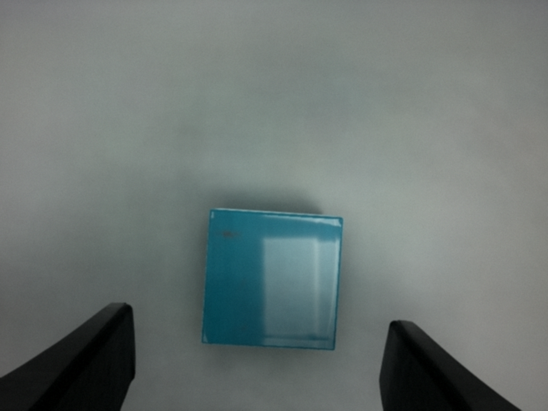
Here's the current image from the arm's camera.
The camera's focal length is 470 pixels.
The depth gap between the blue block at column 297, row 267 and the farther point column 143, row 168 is thirty-seven millimetres.
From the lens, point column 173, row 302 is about one hundred seventy-six millimetres away.
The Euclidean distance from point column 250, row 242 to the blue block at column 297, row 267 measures fifteen millimetres.
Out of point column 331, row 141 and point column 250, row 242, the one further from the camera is point column 331, row 141.
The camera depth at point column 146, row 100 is one hundred seventy-six millimetres.
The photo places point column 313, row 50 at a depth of one hundred seventy-nine millimetres.
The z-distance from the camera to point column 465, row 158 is one hundred eighty-one millimetres.
